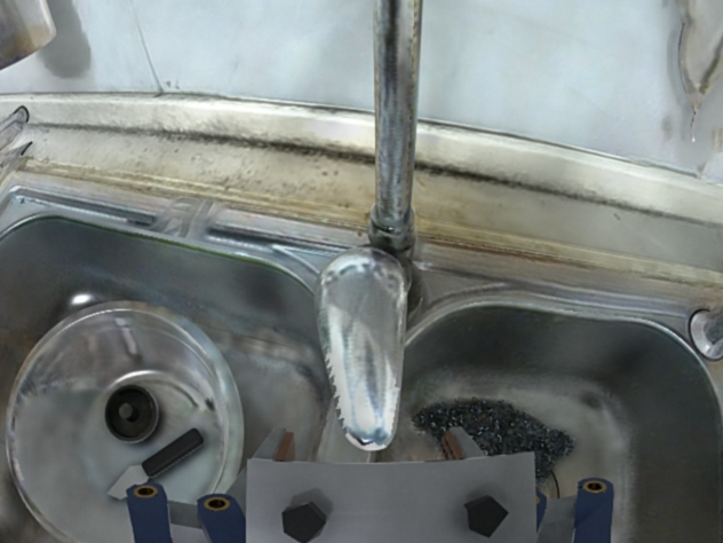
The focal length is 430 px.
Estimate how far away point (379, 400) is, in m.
0.183
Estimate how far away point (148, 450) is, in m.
0.357
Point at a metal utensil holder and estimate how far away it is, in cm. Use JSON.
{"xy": [4, 9], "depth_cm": 23.9}
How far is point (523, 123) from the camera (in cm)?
33.8
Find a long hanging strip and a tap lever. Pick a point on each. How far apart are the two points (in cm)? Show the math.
Long hanging strip: at (712, 31), depth ≈ 20.7 cm
Tap lever: at (356, 293), depth ≈ 21.8 cm
Offset in the image plane ≈ 30.2 cm
Depth offset = 21.8 - 20.7 = 1.1 cm
Straight-line distance = √(offset in the image plane² + depth offset²) = √(30.2² + 1.1²) = 30.2 cm
